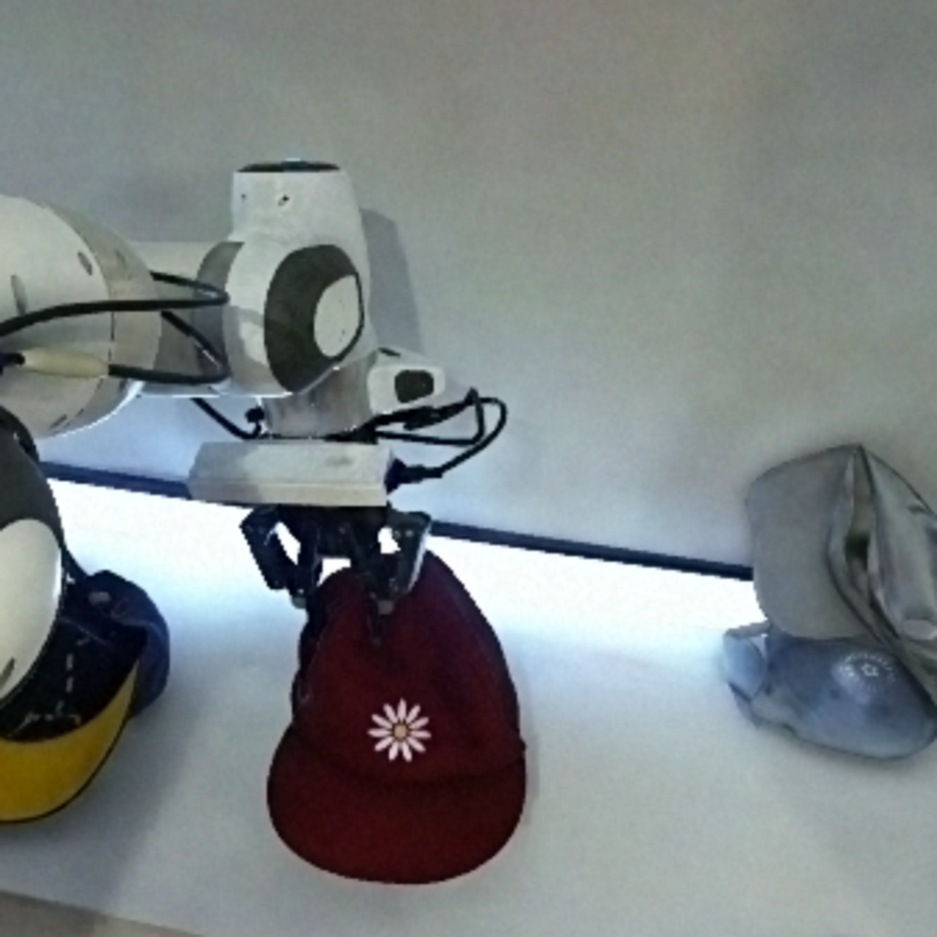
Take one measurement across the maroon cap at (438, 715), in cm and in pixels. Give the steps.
True size ≈ 17.6 cm
Opposite edges: (291, 715), (519, 715)
Apparent size = 519 − 291 = 228 px
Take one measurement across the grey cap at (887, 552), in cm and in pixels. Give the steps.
True size ≈ 14.8 cm
Opposite edges: (837, 639), (920, 496)
Apparent size = √((920 − 837)² + (639 − 496)²) = 165 px
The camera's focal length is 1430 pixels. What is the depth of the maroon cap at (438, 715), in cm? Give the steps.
Depth = focal length × true size / apparent size = 1430 × 17.6 / 228 = 110.4 cm
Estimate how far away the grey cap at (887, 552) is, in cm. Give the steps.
Depth = focal length × true size / apparent size = 1430 × 14.8 / 165 = 128.3 cm
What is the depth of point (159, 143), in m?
1.121
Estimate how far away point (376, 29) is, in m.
1.044
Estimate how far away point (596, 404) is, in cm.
124.9
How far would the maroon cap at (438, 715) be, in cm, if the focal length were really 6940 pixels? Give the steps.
Depth = focal length × true size / apparent size = 6940 × 17.6 / 228 = 535.7 cm
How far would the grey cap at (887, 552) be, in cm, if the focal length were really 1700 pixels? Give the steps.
Depth = focal length × true size / apparent size = 1700 × 14.8 / 165 = 152.5 cm
